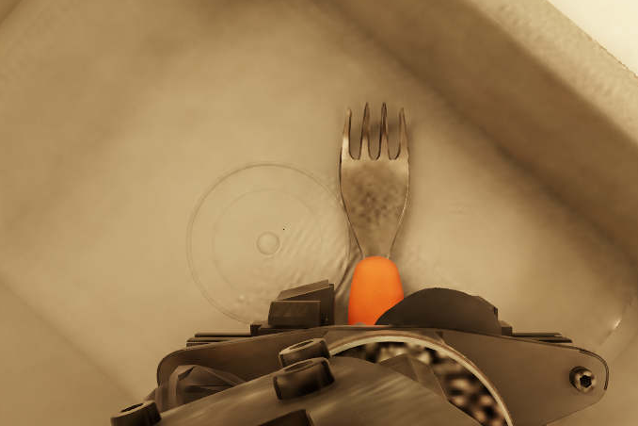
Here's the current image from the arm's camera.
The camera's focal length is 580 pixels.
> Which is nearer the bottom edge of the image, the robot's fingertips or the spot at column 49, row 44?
the robot's fingertips
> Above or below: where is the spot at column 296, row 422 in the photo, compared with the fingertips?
below
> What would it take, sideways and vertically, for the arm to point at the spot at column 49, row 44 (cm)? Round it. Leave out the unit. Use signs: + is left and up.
(12, 10)
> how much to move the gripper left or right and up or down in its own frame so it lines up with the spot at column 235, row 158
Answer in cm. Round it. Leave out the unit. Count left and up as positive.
(5, 6)
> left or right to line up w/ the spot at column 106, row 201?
left
